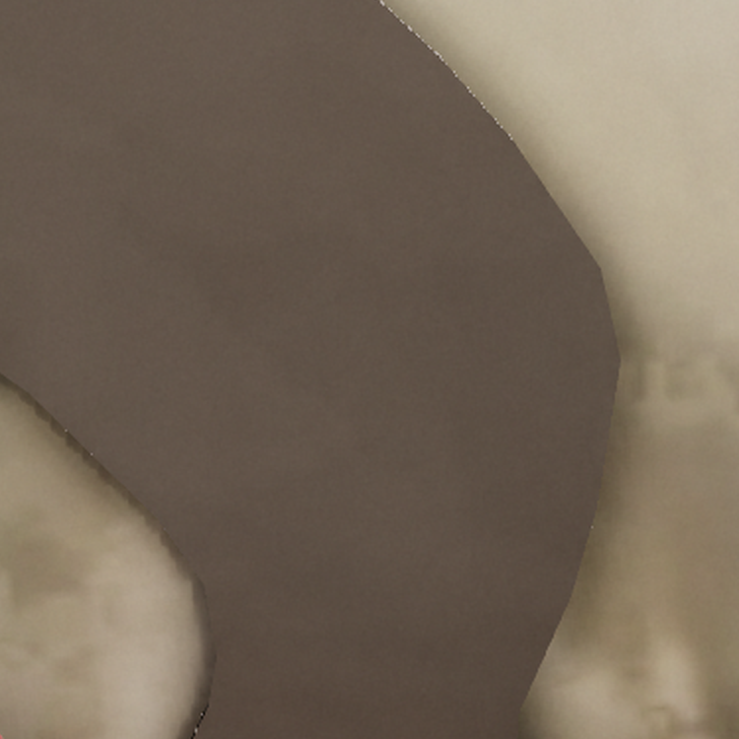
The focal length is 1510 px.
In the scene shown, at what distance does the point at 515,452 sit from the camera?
0.115m

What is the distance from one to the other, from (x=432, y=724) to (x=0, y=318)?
0.046m

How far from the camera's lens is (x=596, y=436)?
115 mm

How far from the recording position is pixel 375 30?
106mm

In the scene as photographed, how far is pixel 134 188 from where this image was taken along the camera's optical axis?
10.8cm

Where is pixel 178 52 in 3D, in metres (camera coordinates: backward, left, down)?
(-0.106, 0.013, -0.022)

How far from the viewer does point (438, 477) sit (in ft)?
0.377

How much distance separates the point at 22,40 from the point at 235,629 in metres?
0.047

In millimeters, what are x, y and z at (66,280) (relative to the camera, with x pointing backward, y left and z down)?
(-110, 22, -7)

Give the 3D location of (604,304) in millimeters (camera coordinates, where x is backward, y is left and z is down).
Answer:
(-112, -17, -5)

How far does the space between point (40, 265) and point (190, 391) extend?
14 mm

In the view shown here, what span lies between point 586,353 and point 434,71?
0.024m

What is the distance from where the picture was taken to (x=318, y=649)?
0.387ft

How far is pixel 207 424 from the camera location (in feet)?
0.372

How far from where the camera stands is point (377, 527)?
11.6 centimetres

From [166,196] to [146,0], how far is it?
1.4 centimetres

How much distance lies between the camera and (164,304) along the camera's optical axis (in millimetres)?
111
